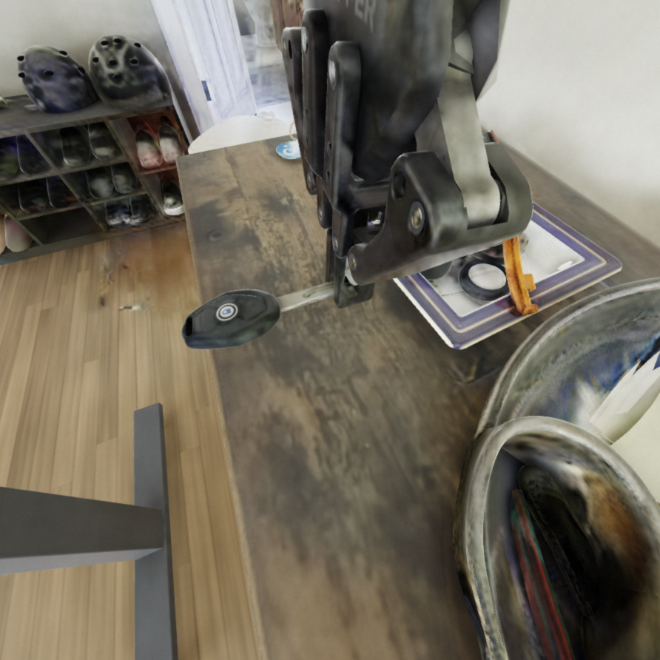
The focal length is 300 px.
Question: depth of the grey rounded shell at <125, 58>
Use centimeters.
Answer: 109.3 cm

Question: Say the depth of the black car key at <214, 330>. Use centimeters.
Answer: 14.7 cm

Question: How far apart are the black car key at <214, 330> and the grey rounded shell at <125, 58> in real space, point to point? Use centimeters.
Answer: 147.6 cm

Question: Work out how far point <426, 539> is from the camera's viewpoint. Use centimeters.
Answer: 13.6 cm

